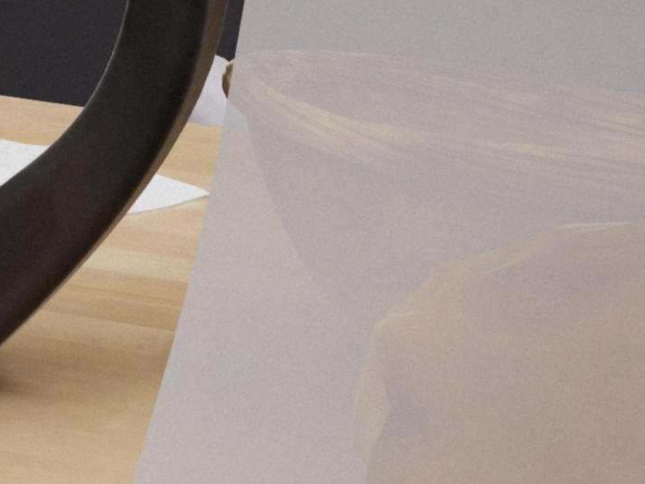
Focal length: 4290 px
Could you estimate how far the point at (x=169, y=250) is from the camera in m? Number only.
1.325
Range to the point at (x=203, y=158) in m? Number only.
1.451
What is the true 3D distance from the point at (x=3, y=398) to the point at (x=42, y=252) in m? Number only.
0.046
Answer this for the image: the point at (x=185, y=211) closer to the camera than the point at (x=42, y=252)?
Nope.
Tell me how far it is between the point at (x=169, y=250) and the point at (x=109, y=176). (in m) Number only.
0.198
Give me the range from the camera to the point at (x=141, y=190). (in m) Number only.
1.146
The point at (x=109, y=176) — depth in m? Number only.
1.128
